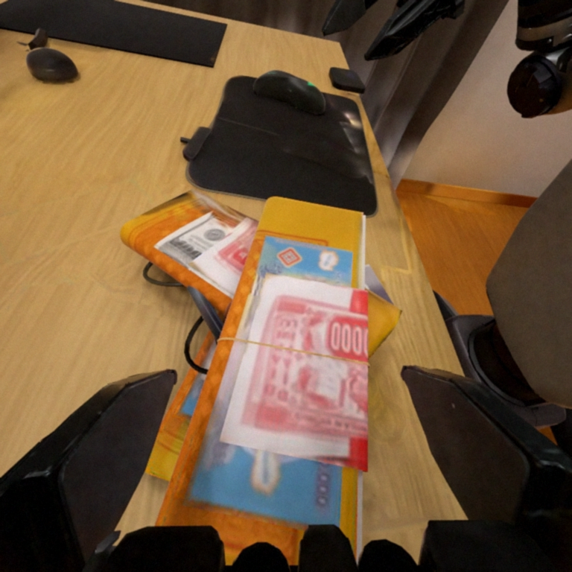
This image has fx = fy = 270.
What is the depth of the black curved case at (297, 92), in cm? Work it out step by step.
Real size ≈ 12.6 cm
Endpoints: (257, 78), (325, 102)
Size in pixels = sqrt((325 - 257)^2 + (102 - 78)^2) = 72 px
Depth = focal length * real size / size in pixels = 270 * 12.6 / 72 = 47.2 cm
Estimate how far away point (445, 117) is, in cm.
141.4
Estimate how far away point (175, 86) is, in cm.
46.7
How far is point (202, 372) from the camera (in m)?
0.174
